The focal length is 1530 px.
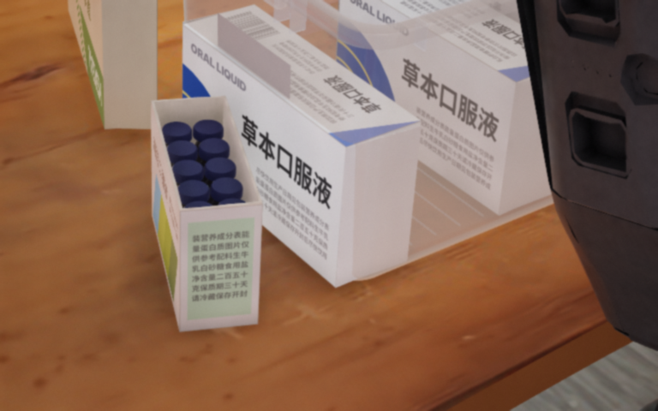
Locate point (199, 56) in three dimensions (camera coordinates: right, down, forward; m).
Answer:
(-0.070, -0.080, 0.823)

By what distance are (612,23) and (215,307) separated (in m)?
0.273

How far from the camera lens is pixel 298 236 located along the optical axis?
2.609 ft

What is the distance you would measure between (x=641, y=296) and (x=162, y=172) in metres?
0.258

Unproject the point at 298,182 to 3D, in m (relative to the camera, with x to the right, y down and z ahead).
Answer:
(-0.016, -0.012, 0.779)

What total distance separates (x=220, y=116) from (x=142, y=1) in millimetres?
87

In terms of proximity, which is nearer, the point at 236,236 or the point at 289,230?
the point at 236,236

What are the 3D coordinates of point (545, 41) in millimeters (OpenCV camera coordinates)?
(84, -64, 591)

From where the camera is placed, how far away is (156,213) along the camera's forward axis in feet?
2.648

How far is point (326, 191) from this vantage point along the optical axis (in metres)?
0.760

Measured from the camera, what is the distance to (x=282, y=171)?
0.789m

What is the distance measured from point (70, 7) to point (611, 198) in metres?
0.497

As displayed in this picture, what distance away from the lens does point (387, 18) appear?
86.4 cm

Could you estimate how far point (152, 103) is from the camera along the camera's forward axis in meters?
0.787

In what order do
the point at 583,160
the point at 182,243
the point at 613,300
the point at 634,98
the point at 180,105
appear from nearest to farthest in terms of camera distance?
1. the point at 634,98
2. the point at 583,160
3. the point at 613,300
4. the point at 182,243
5. the point at 180,105

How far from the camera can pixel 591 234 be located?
614mm

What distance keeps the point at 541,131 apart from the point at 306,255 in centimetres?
20.8

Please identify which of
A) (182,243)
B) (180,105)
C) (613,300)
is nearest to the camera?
(613,300)

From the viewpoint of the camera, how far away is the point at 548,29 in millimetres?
585

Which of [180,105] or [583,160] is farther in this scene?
[180,105]

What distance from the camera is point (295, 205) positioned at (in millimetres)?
789

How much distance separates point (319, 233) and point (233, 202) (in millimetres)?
62

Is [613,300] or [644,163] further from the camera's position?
[613,300]
